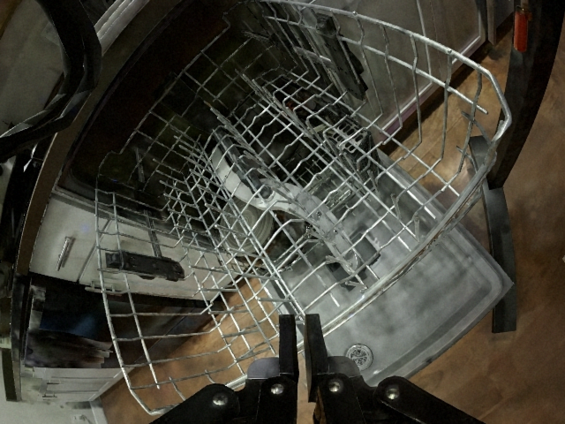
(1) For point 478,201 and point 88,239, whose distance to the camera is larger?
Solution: point 478,201
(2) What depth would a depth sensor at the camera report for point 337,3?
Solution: Point 337,3 sits about 40.6 cm away.
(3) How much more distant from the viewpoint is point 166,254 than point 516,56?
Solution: 46.7 cm.
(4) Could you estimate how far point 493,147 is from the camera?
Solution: About 13.0 cm from the camera.
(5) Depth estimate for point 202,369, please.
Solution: About 109.3 cm.
